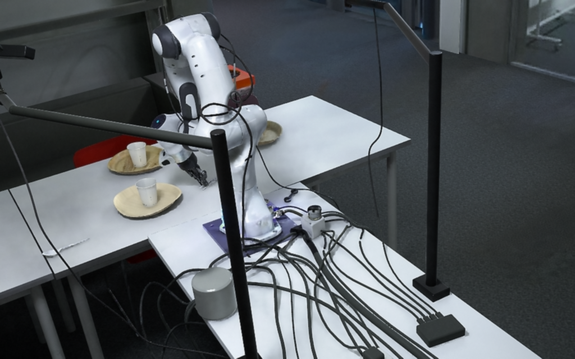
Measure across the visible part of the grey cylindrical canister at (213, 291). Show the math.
True size: about 14.5 cm
Edge pixels: (209, 267), (218, 320)
Size in the image = sqrt((218 - 209)^2 + (320 - 267)^2) = 54 px
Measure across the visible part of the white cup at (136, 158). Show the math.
True size: about 10.9 cm
Edge pixels: (136, 142), (137, 167)
Size in the image = sqrt((137 - 136)^2 + (167 - 142)^2) = 25 px
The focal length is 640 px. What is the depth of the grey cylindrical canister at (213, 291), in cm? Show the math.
Depth = focal length * true size / size in the image = 640 * 14.5 / 54 = 171.9 cm
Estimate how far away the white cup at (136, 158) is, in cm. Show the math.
Depth = focal length * true size / size in the image = 640 * 10.9 / 25 = 279.0 cm
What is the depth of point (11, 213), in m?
2.41
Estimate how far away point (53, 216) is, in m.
2.36
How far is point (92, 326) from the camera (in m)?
2.22
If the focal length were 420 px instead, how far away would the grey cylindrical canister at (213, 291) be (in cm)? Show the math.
Depth = focal length * true size / size in the image = 420 * 14.5 / 54 = 112.8 cm
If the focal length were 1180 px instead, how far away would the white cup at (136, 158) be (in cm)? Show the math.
Depth = focal length * true size / size in the image = 1180 * 10.9 / 25 = 514.5 cm
